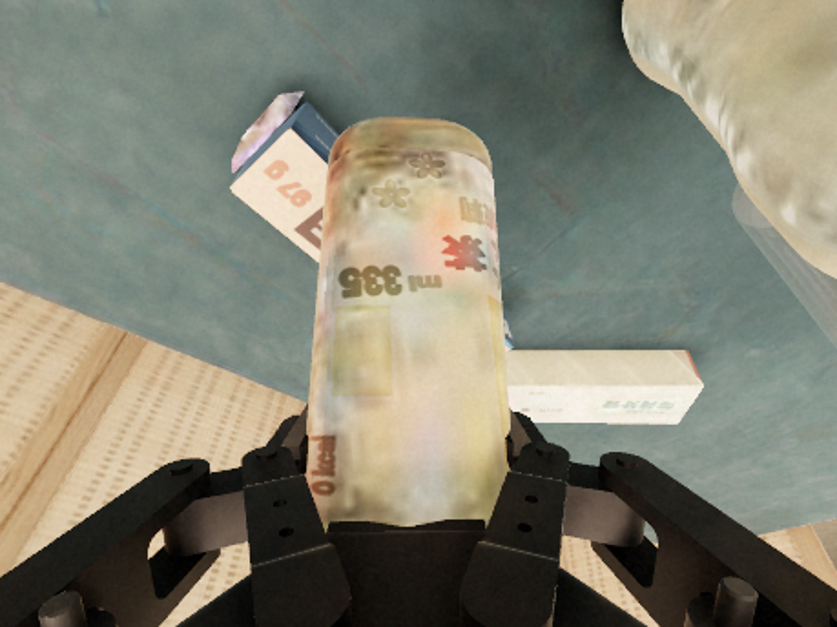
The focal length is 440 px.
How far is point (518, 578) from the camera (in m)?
0.060
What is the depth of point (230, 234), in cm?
31.3
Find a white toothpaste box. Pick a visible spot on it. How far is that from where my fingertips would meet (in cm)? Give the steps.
Where the fingertips would meet: at (407, 429), depth: about 15.3 cm
White toothpaste box: at (662, 380), depth: about 36.3 cm
Ahead = object depth - fingertip depth = 36.3 - 15.3 = 21.0 cm
Right of the fingertips: about 20.5 cm
Down from the fingertips: about -0.3 cm
Total distance = sqrt(ahead^2 + right^2 + down^2) = sqrt(21.0^2 + 20.5^2 + (-0.3)^2) = 29.3 cm
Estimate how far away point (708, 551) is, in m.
0.076
